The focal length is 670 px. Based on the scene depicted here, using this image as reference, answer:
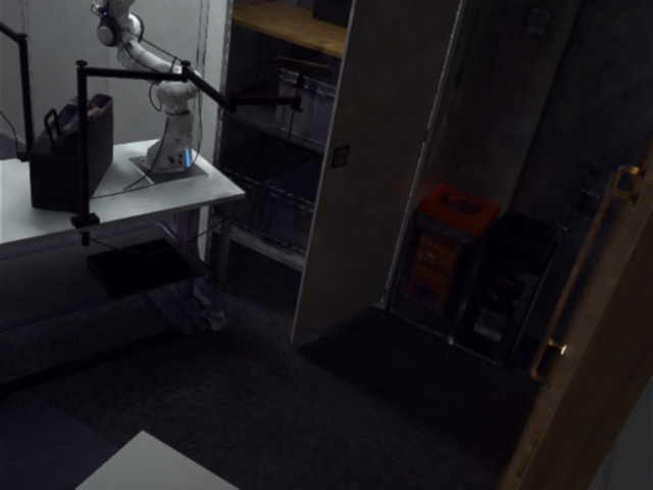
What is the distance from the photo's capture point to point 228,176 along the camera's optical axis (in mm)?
3822

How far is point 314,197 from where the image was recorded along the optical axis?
4.30 m

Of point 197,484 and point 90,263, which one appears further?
point 90,263

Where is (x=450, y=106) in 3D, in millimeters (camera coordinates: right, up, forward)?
(586, 653, 3189)

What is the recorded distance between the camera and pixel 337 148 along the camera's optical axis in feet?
8.79

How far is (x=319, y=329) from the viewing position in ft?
10.75

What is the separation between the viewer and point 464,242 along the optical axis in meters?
3.16

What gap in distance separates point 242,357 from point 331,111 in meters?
1.27

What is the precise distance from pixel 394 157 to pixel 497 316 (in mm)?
935

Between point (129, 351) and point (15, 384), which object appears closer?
point (15, 384)

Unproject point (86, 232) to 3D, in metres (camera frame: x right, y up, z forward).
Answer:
(-0.871, 0.046, 2.445)

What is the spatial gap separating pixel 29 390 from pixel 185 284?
840 millimetres

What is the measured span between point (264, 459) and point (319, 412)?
35.5cm

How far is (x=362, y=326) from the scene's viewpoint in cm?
344.5

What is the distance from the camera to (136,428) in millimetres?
2647

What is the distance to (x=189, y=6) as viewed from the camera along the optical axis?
135.03 inches

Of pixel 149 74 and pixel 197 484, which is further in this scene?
pixel 149 74
